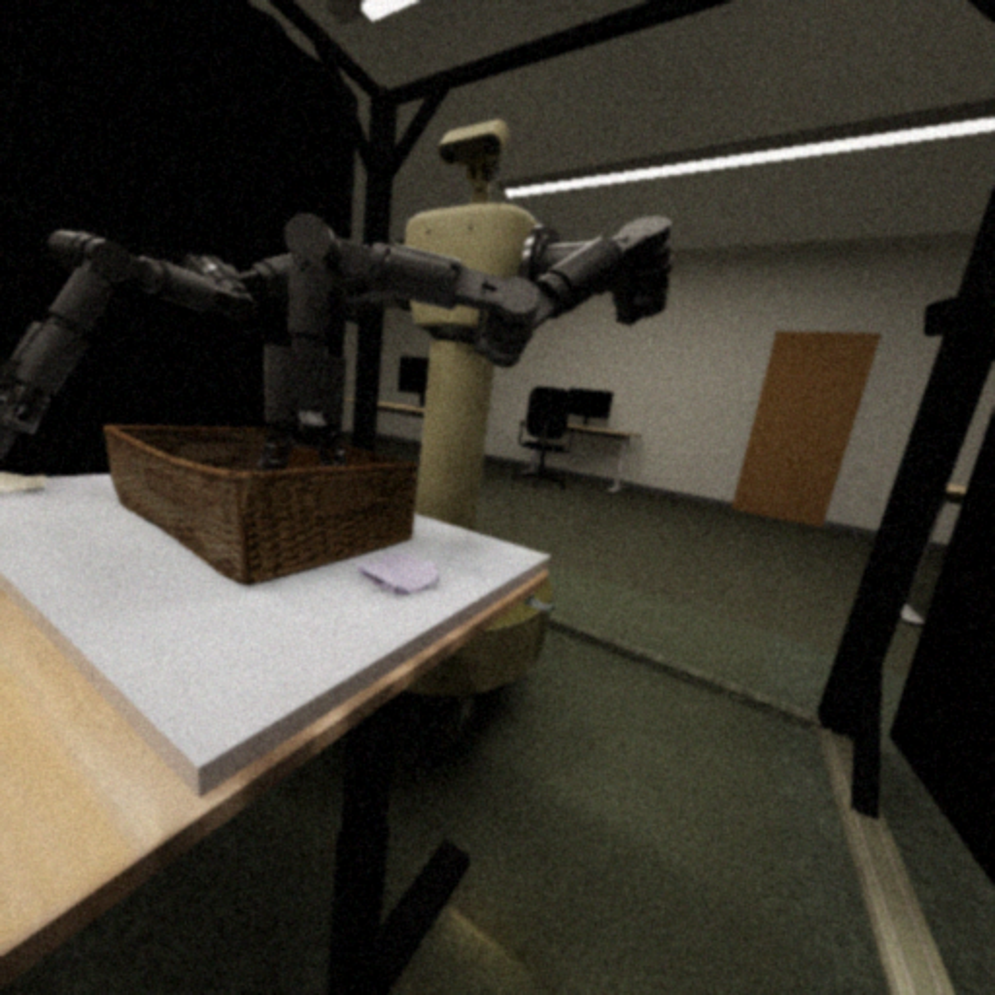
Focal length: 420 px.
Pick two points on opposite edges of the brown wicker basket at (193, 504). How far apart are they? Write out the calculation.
Actual size ≈ 43.3 cm
Opposite edges: (118, 503), (413, 510)
Apparent size = √((413 − 118)² + (510 − 503)²) = 295 px
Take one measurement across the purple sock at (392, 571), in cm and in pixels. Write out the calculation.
Actual size ≈ 9.9 cm
Opposite edges: (358, 561), (433, 583)
Apparent size = √((433 − 358)² + (583 − 561)²) = 78 px
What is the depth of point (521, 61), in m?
1.469
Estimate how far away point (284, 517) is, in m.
0.459
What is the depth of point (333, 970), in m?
0.515
